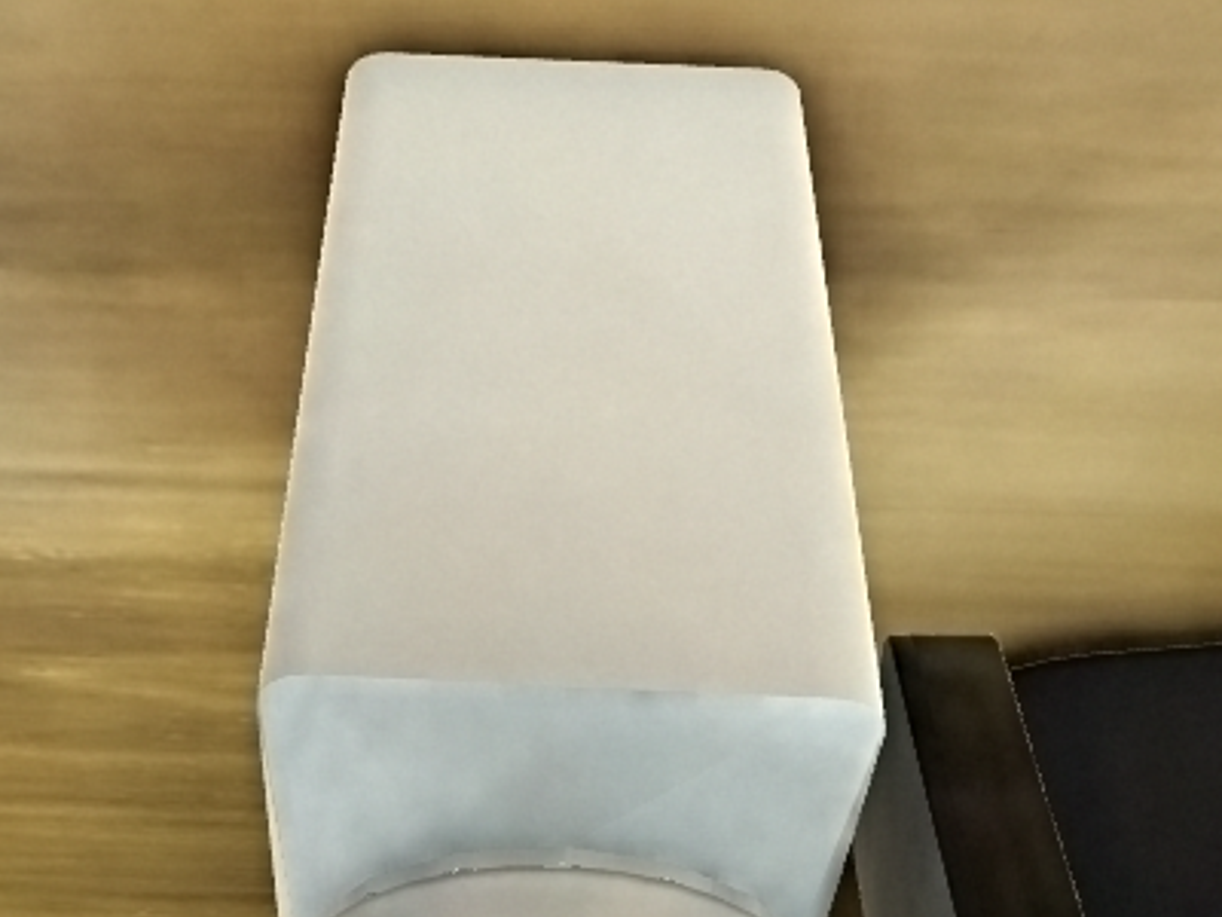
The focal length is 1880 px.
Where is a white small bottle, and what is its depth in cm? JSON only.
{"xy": [704, 701], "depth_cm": 9.9}
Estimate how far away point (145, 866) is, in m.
0.225
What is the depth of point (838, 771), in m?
0.101
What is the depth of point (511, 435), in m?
0.111
